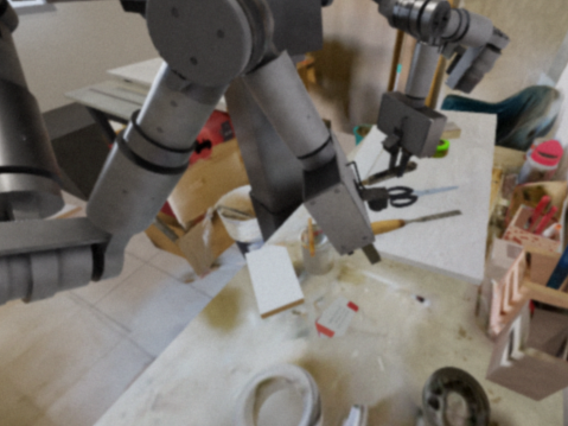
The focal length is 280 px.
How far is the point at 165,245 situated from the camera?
1779 mm

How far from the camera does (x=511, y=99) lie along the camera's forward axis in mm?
1088

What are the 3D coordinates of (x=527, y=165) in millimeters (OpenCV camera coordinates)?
(665, -132, 618)

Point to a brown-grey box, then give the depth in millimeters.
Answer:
[518, 363], 315 millimeters

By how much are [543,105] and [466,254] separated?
32.37 inches

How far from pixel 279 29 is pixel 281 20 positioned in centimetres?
1.5

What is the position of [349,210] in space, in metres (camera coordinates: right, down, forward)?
(0.068, -0.003, 0.263)

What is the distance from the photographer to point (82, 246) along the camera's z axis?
0.359 metres

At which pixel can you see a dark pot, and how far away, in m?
[451,390], 0.340 m

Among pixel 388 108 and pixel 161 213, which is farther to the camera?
pixel 161 213

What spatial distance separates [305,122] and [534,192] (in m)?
0.735

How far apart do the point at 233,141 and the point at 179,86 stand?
4.573 ft

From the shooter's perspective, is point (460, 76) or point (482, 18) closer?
point (482, 18)

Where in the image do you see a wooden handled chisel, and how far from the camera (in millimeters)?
(388, 226), 556 millimeters

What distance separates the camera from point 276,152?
2.416 ft

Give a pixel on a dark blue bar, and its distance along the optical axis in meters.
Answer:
(566, 258), 0.356 meters

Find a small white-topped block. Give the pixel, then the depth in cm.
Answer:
(265, 262), 61.4 cm

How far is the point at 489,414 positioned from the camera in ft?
1.054

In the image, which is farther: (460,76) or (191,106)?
(460,76)

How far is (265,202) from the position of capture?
0.876 meters

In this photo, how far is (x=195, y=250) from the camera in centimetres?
155.5

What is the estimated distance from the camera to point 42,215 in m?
0.409
